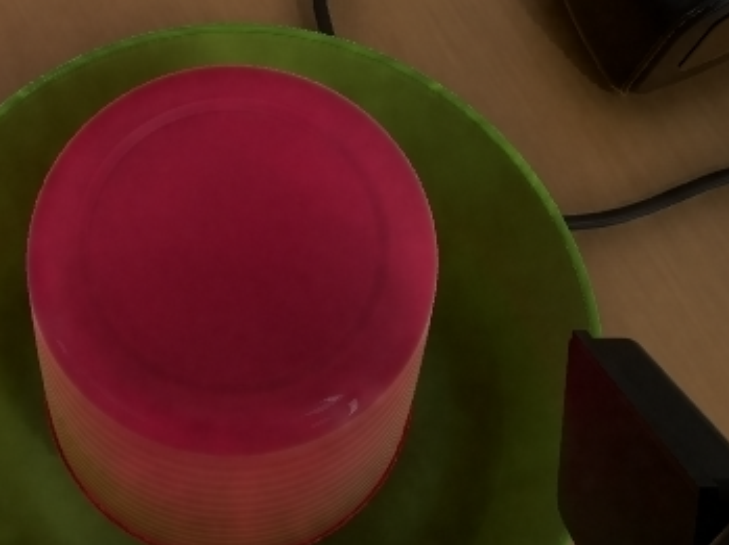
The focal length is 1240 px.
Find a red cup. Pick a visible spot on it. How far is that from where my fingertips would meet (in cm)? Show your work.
Where the fingertips would meet: pixel (182, 379), depth ≈ 15.0 cm
Red cup: pixel (260, 253), depth ≈ 16.7 cm
Forward = object depth - fingertip depth = 16.7 - 15.0 = 1.7 cm
Right of the fingertips ≈ 1.0 cm
Down from the fingertips ≈ -1.5 cm
Total distance = √(forward² + right² + down²) = √(1.7² + 1.0² + (-1.5)²) = 2.5 cm
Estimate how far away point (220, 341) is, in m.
0.163
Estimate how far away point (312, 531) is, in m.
0.224
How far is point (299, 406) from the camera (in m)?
0.160
